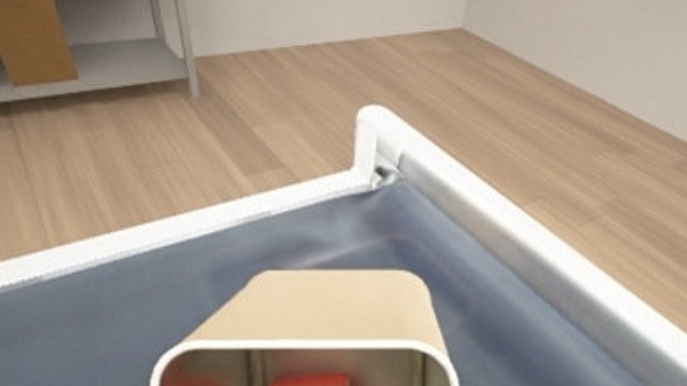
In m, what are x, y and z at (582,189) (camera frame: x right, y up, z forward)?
(0.911, 0.010, 1.765)

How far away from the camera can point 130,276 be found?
0.299m

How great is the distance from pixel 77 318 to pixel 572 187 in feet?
5.945

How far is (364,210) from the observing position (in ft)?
1.199

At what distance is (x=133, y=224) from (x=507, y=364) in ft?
4.570

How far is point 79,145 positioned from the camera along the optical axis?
5.901 feet

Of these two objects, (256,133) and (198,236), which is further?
(256,133)

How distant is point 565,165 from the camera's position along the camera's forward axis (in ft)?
6.254

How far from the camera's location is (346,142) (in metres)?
1.940

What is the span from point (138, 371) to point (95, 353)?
2.6cm

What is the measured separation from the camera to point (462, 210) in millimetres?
336

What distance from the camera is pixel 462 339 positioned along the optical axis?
0.267 metres

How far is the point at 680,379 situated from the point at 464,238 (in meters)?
0.154

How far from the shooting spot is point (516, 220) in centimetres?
31.3

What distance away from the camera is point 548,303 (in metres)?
0.283

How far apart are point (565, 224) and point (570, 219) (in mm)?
43

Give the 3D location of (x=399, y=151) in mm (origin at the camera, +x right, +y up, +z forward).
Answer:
(47, 31, 389)

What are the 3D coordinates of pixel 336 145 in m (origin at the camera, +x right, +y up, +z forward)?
(-0.011, 0.169, 1.913)

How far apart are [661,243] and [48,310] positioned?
1753 mm
